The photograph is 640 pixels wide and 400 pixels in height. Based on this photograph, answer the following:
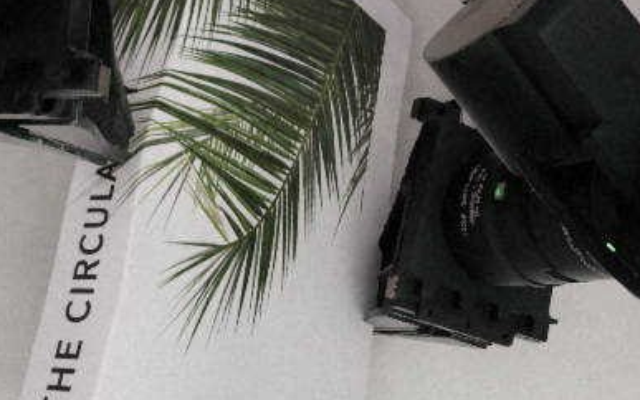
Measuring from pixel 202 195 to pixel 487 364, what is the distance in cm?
21.0

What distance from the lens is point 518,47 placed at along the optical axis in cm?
40.1

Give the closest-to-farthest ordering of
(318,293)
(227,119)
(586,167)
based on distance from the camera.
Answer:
(586,167) < (227,119) < (318,293)

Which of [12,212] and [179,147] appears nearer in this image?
[179,147]

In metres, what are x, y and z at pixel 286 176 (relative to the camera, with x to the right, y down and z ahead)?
(-0.014, -0.010, 0.506)

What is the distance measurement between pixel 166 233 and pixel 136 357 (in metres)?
0.047

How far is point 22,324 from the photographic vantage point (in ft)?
1.874

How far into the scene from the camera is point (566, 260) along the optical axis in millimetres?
455

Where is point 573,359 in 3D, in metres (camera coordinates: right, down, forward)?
(0.127, 0.080, 0.612)

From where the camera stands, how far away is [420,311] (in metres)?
0.506

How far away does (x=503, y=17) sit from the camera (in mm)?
406

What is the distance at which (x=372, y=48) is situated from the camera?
0.583 meters

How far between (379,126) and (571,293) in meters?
0.138

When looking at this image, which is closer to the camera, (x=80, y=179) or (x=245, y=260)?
(x=80, y=179)

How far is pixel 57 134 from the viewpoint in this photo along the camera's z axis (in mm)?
386

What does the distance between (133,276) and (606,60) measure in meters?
0.176

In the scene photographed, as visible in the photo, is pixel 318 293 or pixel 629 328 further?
pixel 629 328

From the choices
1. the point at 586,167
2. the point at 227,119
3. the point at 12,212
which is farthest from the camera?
the point at 12,212

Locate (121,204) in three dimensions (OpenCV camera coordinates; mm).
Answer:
(-71, 1, 430)

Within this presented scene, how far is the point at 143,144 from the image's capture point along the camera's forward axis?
17.21 inches

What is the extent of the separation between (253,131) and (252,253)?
0.050m

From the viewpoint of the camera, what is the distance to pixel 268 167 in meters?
0.495
